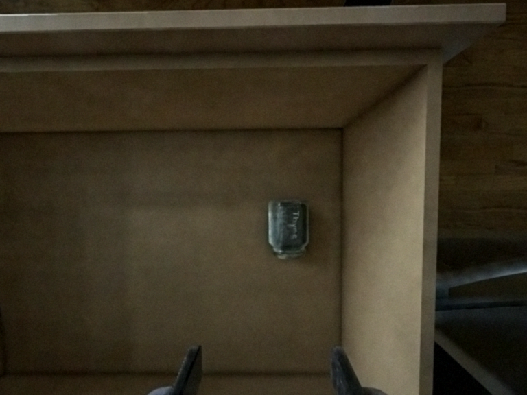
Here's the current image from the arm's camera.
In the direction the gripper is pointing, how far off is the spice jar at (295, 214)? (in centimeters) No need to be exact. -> The spice jar at (295, 214): 21 cm.
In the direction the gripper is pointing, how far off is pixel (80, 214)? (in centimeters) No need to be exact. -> Pixel (80, 214): 27 cm.
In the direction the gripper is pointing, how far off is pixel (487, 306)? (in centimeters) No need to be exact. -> Pixel (487, 306): 18 cm.
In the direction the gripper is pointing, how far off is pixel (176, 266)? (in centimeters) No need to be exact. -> Pixel (176, 266): 27 cm.
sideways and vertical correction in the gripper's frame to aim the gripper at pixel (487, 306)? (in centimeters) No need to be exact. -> It's 31 cm right and 7 cm down.
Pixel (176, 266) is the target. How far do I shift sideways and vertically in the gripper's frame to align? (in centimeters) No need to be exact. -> Move 16 cm left and 4 cm down.
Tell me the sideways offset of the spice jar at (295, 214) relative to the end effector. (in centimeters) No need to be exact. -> 5 cm right, approximately.
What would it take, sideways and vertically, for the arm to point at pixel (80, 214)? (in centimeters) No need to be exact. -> Jog 33 cm left and 5 cm up.
